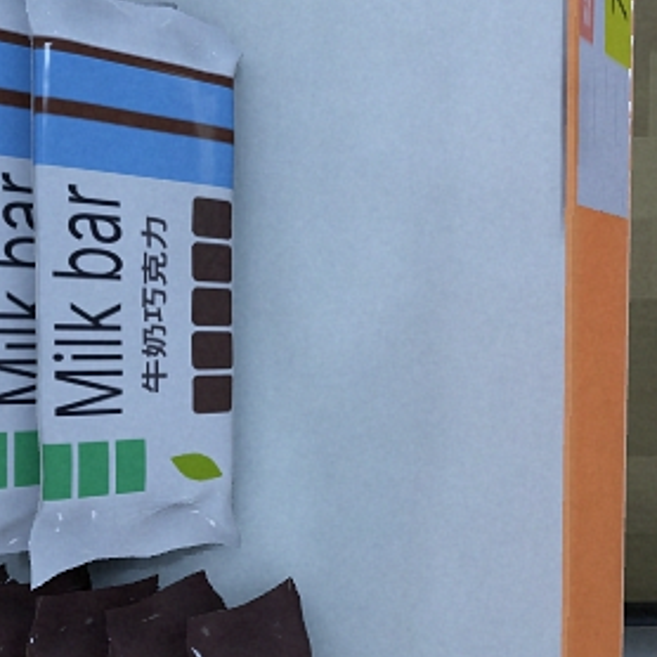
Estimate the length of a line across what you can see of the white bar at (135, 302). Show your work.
Real size ≈ 14.6 cm
Edge pixels: (128, 2), (141, 557)
Size in the image = √((141 - 128)² + (557 - 2)²) = 555 px
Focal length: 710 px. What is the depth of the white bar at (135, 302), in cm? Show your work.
Depth = focal length · real size / size in the image = 710 · 14.6 / 555 = 18.7 cm
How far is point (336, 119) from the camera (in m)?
0.201
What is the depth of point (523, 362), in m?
0.206
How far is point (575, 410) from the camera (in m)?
0.193
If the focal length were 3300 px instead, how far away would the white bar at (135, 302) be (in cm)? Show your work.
Depth = focal length · real size / size in the image = 3300 · 14.6 / 555 = 86.8 cm
